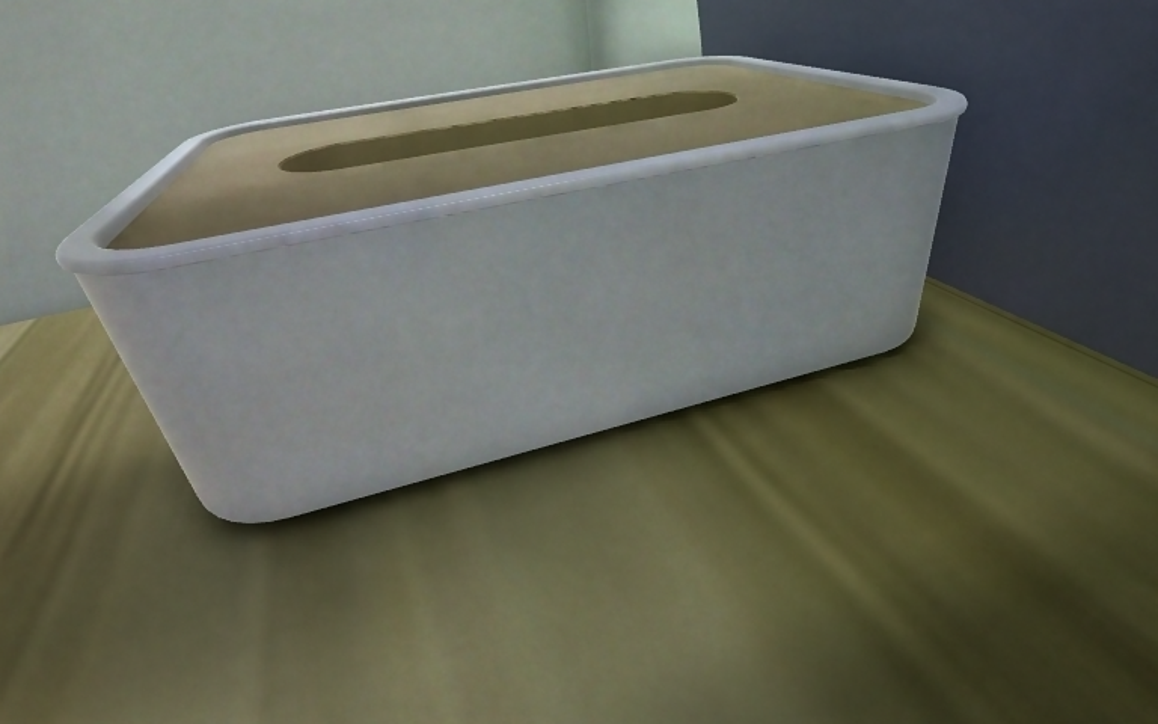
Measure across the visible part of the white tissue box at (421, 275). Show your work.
Actual span ≈ 16.3 cm
Opposite edges: (122, 359), (955, 128)
Span in the image = √((955 - 122)² + (359 - 128)²) = 864 px
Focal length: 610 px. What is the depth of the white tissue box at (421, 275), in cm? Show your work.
Depth = focal length · actual span / span in the image = 610 · 16.3 / 864 = 11.5 cm
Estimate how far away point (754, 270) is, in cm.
12.9
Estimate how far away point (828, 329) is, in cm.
14.3
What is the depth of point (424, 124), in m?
0.17
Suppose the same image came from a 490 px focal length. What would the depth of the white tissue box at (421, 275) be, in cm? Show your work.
Depth = focal length · actual span / span in the image = 490 · 16.3 / 864 = 9.2 cm
